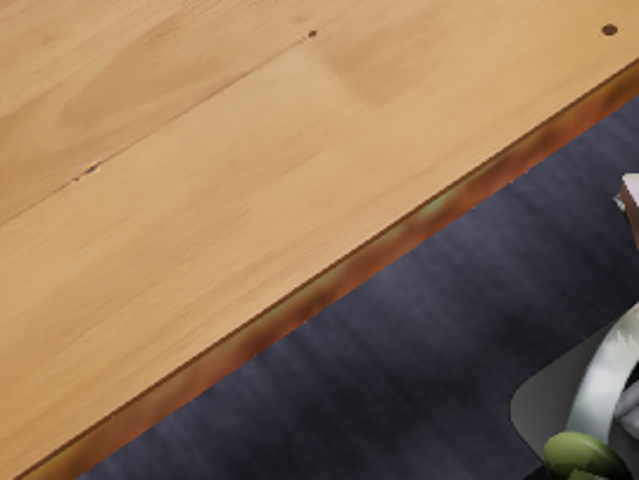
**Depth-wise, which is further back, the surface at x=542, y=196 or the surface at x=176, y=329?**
The surface at x=542, y=196.

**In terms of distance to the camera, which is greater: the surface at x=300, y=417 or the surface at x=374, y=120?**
The surface at x=300, y=417.

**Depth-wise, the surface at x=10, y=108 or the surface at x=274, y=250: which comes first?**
The surface at x=274, y=250.

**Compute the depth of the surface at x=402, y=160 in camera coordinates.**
About 63.5 cm.

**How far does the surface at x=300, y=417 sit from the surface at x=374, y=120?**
About 96.3 cm.

